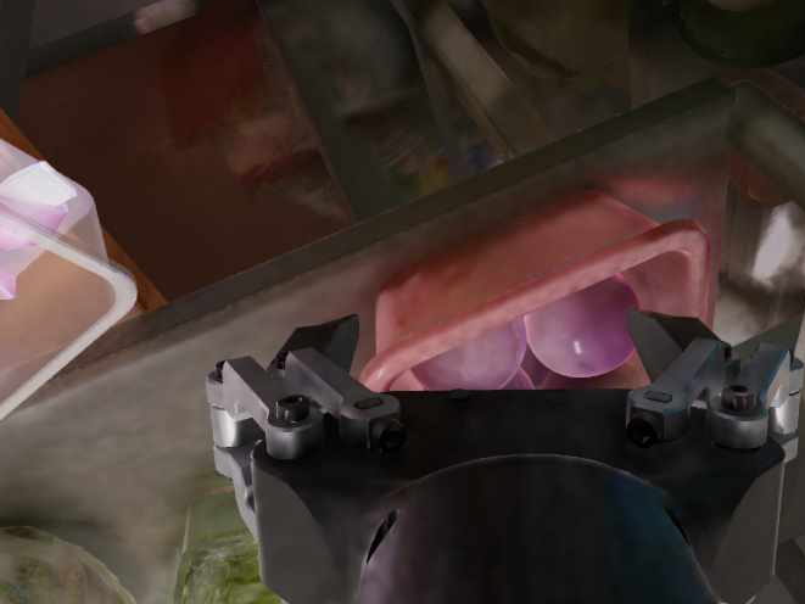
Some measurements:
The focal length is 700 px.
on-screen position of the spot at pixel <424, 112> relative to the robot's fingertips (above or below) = above
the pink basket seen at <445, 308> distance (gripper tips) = 0.132 meters
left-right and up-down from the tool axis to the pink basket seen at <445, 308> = left 0.020 meters and down 0.037 meters
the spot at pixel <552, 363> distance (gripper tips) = 0.208 meters
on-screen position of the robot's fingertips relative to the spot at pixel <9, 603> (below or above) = above
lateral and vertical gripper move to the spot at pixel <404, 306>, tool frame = left 0.042 meters and down 0.039 meters
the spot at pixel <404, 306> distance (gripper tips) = 0.147 meters
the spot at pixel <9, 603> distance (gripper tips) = 0.328 meters
